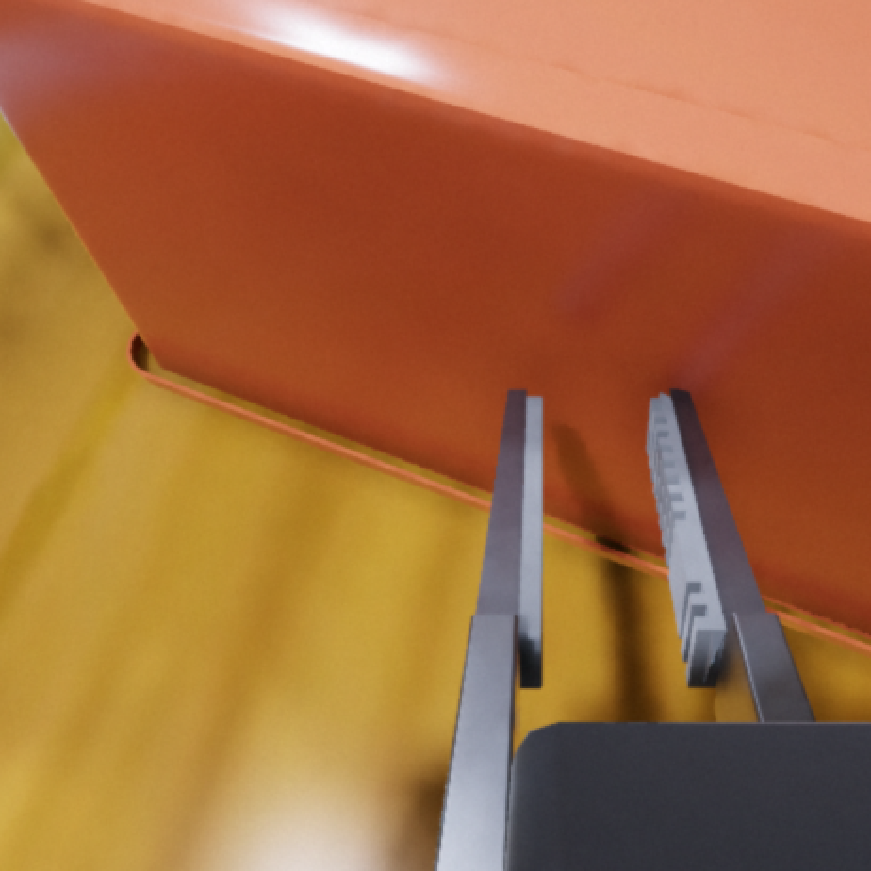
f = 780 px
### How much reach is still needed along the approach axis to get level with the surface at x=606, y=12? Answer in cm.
Estimated 1.1 cm.

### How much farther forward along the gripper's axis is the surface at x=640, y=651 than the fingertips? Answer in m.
Around 0.012 m to go.

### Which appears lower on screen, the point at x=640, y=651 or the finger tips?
The point at x=640, y=651 is lower in the image.

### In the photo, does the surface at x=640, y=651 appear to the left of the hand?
nope

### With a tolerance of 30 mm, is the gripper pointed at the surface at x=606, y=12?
nope

